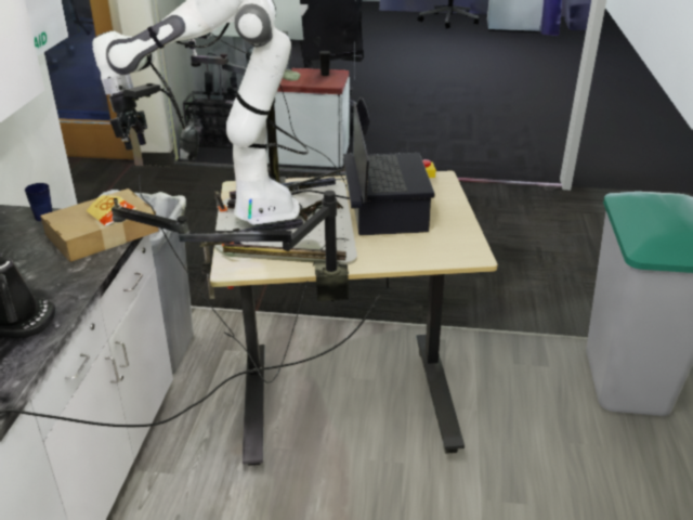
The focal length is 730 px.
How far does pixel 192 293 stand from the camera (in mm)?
3712

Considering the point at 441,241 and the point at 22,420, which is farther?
the point at 441,241

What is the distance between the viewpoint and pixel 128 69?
7.004ft

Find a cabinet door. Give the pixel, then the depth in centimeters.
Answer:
[146, 351], 270.9 centimeters

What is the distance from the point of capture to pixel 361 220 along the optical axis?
7.979 ft

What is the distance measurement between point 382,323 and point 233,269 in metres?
1.341

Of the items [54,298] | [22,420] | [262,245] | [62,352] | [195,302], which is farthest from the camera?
[195,302]

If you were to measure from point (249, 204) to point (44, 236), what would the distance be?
0.724 m

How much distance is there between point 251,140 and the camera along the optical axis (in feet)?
7.352

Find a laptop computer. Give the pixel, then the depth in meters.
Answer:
[388, 170], 2.526 meters

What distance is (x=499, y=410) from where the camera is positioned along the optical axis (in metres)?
3.017

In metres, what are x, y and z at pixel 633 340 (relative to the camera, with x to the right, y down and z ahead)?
(1.096, 0.307, 2.785)

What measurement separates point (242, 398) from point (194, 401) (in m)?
0.198

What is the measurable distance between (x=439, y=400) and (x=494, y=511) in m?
0.492

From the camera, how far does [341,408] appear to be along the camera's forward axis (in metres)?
3.019

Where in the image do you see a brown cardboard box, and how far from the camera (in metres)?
(65, 230), 2.379 metres

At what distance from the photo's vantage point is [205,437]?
2.885 metres

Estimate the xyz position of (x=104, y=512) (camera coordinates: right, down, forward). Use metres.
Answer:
(-0.804, 0.840, 2.428)

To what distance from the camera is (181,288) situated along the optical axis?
317.4 cm

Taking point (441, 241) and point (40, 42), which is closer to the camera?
point (441, 241)
